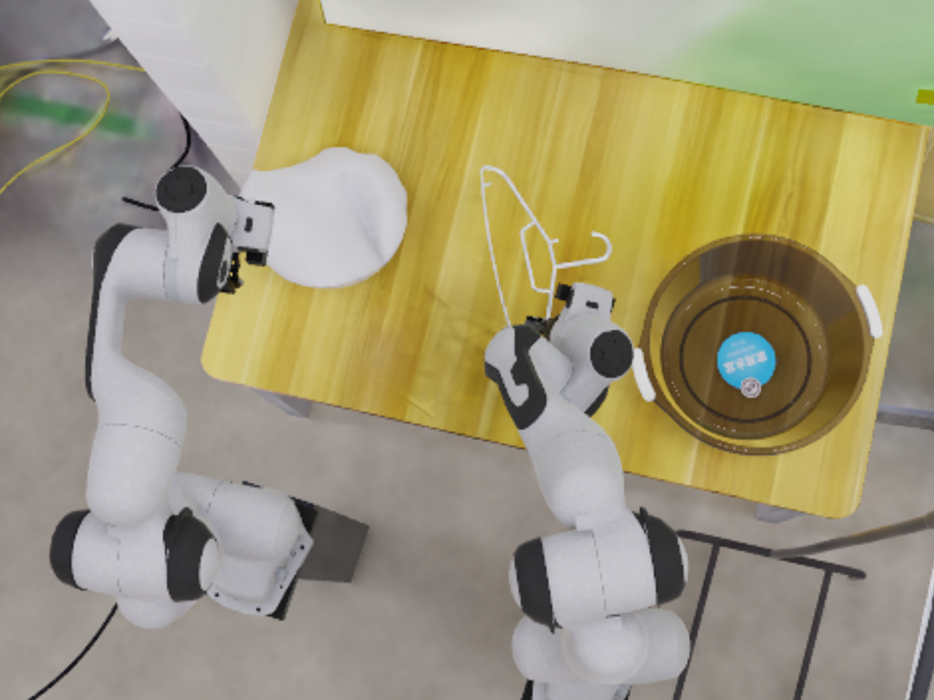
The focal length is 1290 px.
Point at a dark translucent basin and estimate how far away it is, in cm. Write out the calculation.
Pixel: (736, 307)
Opposite edges: (654, 293), (858, 396)
Size in the image = √((858 - 654)² + (396 - 293)²) = 229 px
Physical size ≈ 37.1 cm
Depth = focal length · physical size / size in the image = 1290 · 37.1 / 229 = 209.0 cm
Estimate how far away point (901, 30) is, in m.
2.10
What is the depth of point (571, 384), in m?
1.89
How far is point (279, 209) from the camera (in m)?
2.35
